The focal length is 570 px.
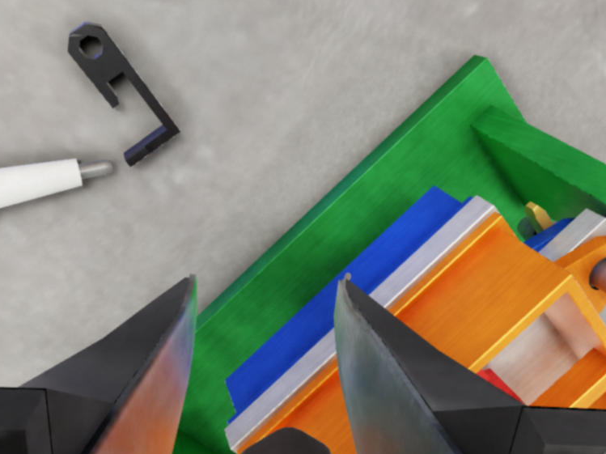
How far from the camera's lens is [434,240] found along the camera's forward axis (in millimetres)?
201

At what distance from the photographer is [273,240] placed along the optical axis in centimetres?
27.4

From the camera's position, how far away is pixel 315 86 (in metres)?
0.249

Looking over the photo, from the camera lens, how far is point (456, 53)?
0.266 meters

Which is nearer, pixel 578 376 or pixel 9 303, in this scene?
pixel 578 376

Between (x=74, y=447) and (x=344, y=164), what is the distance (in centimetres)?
21.8

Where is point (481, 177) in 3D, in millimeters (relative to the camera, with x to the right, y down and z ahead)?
(88, -25, 286)

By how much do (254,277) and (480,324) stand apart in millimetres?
118

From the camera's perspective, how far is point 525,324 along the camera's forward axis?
0.169 meters

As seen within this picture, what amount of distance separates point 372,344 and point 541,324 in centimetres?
14.9

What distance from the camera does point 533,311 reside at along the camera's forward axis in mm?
168

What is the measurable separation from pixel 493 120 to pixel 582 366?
0.116m

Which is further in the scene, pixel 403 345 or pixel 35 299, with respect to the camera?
pixel 35 299

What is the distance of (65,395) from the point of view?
0.196 ft

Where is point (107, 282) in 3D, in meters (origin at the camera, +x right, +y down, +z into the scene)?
(-0.087, 0.024, 0.253)

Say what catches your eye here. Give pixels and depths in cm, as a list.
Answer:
- black hooked bar (112,65): 20.8 cm
- cotter (533,212): 22.5 cm

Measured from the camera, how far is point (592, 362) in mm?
198

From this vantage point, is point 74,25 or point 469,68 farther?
point 469,68
